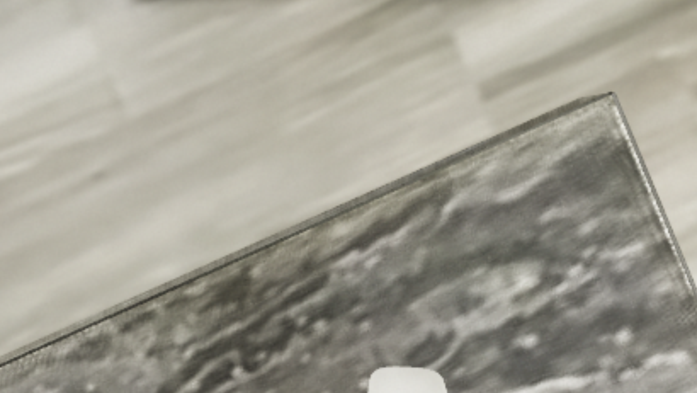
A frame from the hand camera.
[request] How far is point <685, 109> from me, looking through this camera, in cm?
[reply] 121
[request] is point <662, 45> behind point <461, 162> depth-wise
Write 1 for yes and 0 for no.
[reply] 1
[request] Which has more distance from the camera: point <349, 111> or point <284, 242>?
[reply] point <349, 111>
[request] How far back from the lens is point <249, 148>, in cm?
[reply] 122
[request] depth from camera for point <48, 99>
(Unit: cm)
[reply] 122
